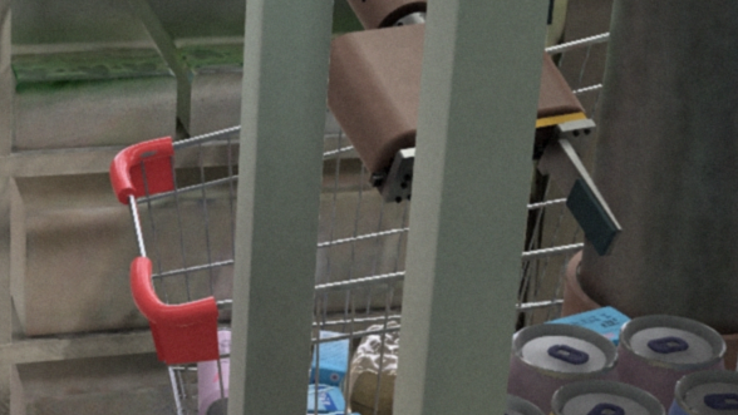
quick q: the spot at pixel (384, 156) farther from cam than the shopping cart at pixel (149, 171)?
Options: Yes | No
No
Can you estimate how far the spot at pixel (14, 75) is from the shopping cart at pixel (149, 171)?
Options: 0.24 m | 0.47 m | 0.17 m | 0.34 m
0.17 m
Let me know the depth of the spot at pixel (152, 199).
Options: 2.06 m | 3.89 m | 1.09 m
2.06 m
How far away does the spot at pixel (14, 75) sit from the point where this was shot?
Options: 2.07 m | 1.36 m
2.07 m
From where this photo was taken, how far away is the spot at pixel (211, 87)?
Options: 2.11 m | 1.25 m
2.11 m
